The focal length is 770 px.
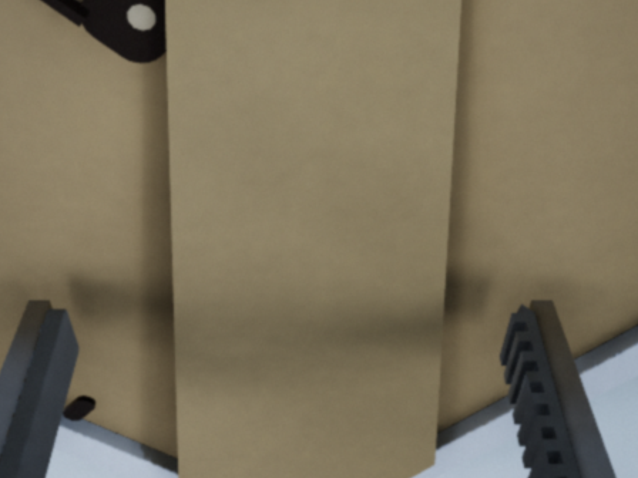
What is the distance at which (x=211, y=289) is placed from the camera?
0.13m

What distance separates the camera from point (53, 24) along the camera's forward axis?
0.10 m

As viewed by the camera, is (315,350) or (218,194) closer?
(218,194)

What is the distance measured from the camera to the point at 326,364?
0.14 meters

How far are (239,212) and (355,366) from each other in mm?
42

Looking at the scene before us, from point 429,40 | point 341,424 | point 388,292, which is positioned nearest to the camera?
point 429,40

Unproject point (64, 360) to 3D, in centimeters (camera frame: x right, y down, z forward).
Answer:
(-4.3, 2.0, 12.9)

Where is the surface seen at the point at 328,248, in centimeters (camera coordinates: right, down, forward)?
(0.2, 0.2, 12.6)

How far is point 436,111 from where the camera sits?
4.29 inches

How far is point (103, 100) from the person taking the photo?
0.365 ft

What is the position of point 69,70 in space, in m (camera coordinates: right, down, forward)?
(-0.035, -0.024, 0.108)

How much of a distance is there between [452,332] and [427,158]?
0.05 meters

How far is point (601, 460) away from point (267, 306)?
0.191 feet

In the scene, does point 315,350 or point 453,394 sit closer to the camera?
point 315,350

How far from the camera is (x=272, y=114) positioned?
0.357 feet

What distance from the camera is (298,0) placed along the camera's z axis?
0.321ft

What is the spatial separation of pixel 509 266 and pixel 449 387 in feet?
0.12

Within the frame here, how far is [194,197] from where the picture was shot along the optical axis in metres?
0.12

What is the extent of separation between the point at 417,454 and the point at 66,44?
0.11m

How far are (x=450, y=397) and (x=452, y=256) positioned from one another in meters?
0.04

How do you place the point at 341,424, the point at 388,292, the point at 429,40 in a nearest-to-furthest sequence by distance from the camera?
1. the point at 429,40
2. the point at 388,292
3. the point at 341,424

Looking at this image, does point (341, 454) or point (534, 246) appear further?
point (341, 454)

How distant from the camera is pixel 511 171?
12.2 cm
